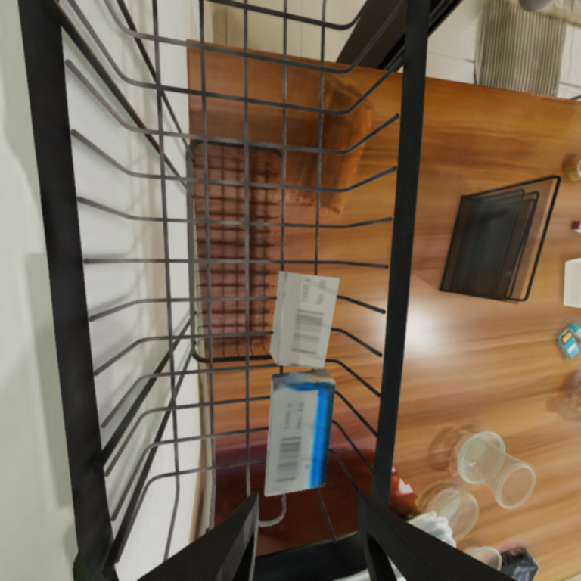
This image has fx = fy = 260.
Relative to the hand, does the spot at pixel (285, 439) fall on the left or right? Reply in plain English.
The spot at pixel (285, 439) lies to the gripper's left.
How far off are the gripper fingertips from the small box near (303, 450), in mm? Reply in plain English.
The small box near (303, 450) lies roughly 31 millimetres from the fingertips.
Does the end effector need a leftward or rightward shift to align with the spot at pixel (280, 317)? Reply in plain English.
For alignment with the spot at pixel (280, 317), the direction of travel is left.
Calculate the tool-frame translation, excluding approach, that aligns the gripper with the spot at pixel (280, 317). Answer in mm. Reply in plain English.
The sideways and vertical offset from the gripper's axis to the spot at pixel (280, 317) is 14 millimetres left and 88 millimetres up.
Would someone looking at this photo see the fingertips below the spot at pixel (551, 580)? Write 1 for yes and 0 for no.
0.
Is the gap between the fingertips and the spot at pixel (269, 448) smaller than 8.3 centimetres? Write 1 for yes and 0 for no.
1
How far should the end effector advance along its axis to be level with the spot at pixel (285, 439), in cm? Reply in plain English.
The approach depth from the fingertips to the spot at pixel (285, 439) is about 2.7 centimetres.
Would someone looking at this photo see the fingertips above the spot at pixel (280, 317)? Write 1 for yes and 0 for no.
0.
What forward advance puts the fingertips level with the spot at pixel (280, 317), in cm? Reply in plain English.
The gripper's remaining advance to be level with the spot at pixel (280, 317) is 1.6 centimetres.
